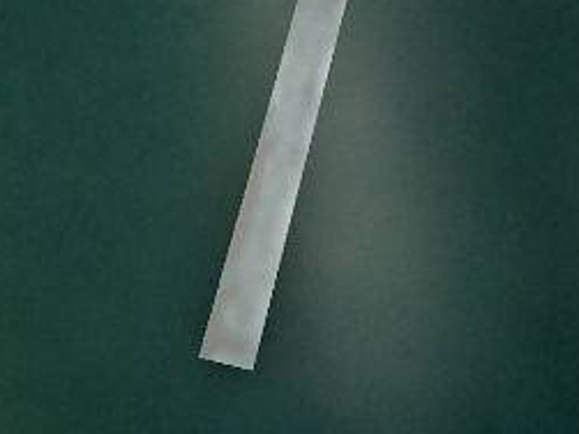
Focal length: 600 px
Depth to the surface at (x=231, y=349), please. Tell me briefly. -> 9.7 cm.
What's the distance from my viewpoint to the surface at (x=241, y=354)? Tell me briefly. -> 9.7 cm, roughly.
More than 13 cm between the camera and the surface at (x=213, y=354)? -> no
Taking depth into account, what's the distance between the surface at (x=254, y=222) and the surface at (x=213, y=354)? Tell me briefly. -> I get 2.2 cm.
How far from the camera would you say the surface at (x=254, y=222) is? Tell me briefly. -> 10.1 cm from the camera.
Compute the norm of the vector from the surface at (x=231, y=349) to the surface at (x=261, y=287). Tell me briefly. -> The distance is about 1.1 cm.
